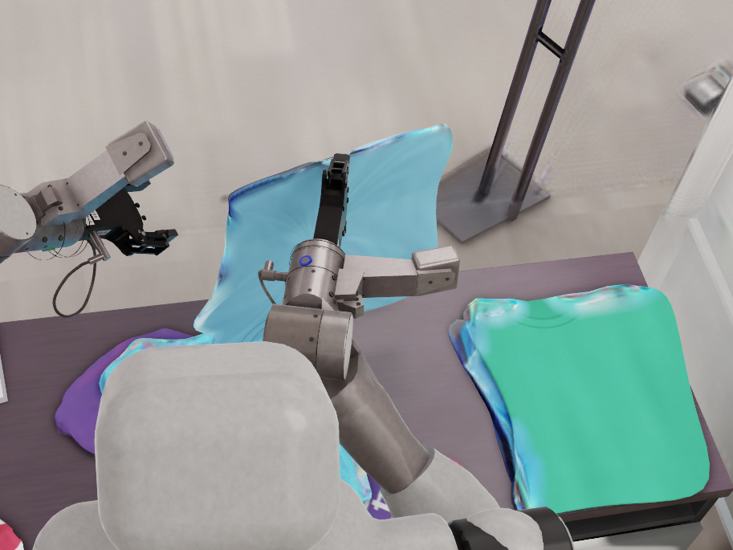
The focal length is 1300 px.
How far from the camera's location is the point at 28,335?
1.760 metres

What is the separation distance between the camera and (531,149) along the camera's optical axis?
2.578 meters

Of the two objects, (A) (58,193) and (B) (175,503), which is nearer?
(B) (175,503)

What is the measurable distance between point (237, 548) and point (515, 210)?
2.007 metres

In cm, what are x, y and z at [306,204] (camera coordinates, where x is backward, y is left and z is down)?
(-149.9, 6.9, -8.2)

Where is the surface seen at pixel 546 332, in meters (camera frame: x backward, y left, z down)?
(-1.847, -0.254, 0.082)

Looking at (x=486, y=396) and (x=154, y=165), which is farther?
(x=486, y=396)

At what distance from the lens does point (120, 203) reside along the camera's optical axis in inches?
53.36

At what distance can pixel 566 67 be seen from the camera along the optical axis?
7.796 feet

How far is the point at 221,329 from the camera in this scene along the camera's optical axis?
5.376 ft

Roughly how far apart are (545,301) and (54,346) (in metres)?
0.695

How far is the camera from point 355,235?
159.7 centimetres

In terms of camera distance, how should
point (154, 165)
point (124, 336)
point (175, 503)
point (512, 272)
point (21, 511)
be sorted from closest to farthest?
1. point (175, 503)
2. point (154, 165)
3. point (21, 511)
4. point (124, 336)
5. point (512, 272)

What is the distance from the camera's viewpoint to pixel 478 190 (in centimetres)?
279.6

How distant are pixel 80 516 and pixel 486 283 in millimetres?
1044

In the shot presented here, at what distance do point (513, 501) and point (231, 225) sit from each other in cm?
54.6

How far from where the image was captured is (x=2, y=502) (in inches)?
63.65
